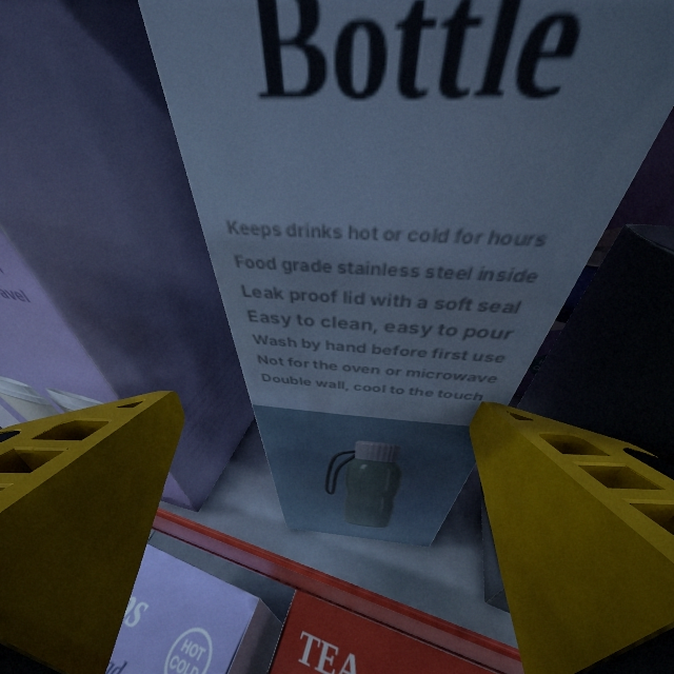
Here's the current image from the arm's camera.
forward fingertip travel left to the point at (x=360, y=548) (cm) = 1
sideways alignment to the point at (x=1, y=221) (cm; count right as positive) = -8
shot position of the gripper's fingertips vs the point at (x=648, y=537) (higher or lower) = higher
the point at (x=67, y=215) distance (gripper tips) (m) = 0.10
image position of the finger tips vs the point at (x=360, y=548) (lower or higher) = higher
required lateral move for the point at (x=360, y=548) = right
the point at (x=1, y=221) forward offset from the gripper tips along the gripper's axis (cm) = 1
